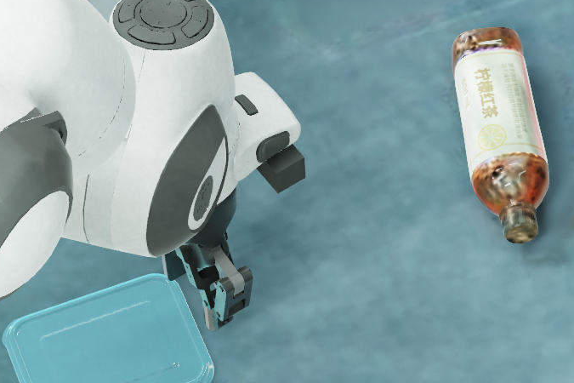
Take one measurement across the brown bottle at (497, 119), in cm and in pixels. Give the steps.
Actual size ≈ 6.2 cm
Endpoints: (462, 127), (536, 112)
Size in pixels = √((536 − 462)² + (127 − 112)²) = 76 px
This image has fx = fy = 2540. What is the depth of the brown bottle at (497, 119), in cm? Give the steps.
Distance = focal length × actual size ÷ size in pixels = 2540 × 6.2 ÷ 76 = 207.2 cm
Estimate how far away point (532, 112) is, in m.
2.091
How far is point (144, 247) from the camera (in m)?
1.706
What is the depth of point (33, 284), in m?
2.049
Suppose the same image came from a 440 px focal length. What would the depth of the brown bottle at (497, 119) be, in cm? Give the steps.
Distance = focal length × actual size ÷ size in pixels = 440 × 6.2 ÷ 76 = 35.9 cm
